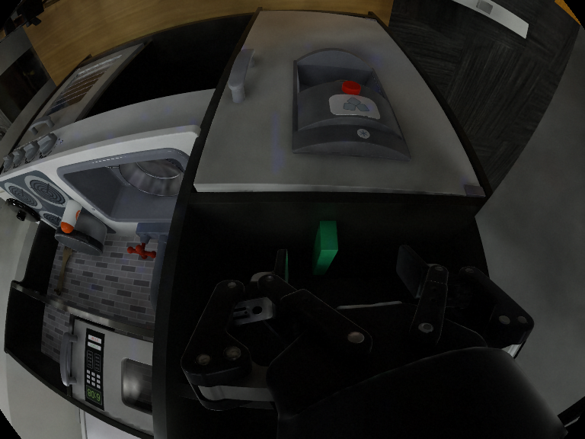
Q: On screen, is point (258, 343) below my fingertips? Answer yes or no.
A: Yes.
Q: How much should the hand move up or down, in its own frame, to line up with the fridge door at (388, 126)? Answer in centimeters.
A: For the arm to point straight at the fridge door at (388, 126), its up/down shift in the gripper's own frame is 9.8 cm up.
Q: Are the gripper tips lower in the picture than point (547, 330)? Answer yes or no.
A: No.
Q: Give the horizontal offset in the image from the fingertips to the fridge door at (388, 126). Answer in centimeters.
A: The left-right offset of the fridge door at (388, 126) with respect to the end effector is 4.7 cm right.
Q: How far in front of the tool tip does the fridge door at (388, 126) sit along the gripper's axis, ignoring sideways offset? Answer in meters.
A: To be level with the fridge door at (388, 126), the gripper must still advance 0.051 m.
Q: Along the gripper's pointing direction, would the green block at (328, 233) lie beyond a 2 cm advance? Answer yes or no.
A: yes
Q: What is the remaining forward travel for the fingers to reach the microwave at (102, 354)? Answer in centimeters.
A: Depth-wise, along the approach, the microwave at (102, 354) lies in front of the fingers by 1.5 cm.
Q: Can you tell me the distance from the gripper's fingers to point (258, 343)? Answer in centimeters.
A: Point (258, 343) is located 29.9 cm from the end effector's fingertips.
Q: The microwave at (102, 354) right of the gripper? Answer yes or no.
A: no
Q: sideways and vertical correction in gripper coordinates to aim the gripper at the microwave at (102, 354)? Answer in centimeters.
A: To line the gripper up with the microwave at (102, 354) in its own frame, it should move 33.4 cm left and 20.0 cm down.
